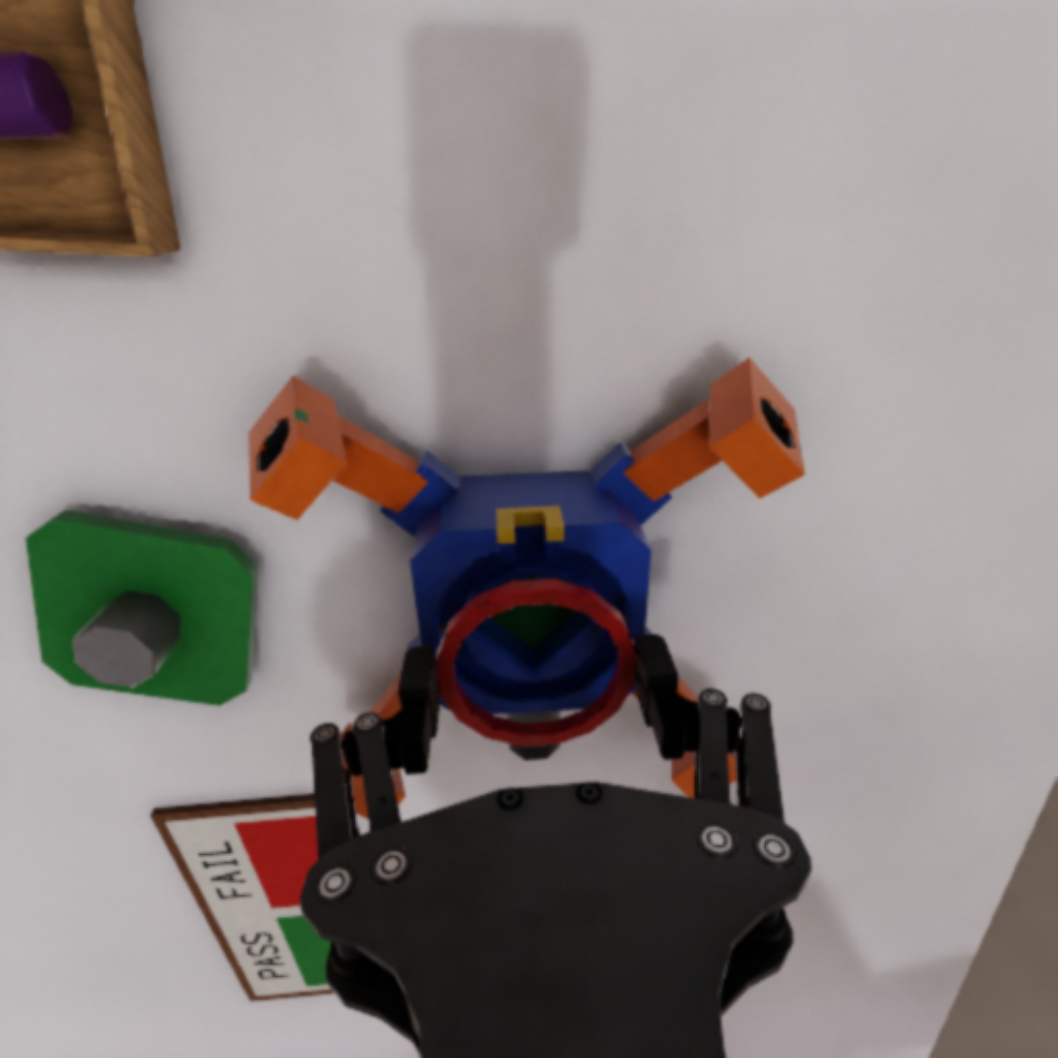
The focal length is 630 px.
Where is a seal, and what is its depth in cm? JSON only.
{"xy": [625, 641], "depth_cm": 17.3}
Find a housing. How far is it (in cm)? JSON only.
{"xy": [608, 558], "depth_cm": 18.3}
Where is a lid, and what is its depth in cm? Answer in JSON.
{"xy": [125, 618], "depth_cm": 20.0}
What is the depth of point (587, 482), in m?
0.20
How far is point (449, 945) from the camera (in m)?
0.10
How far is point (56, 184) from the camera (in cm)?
16.3
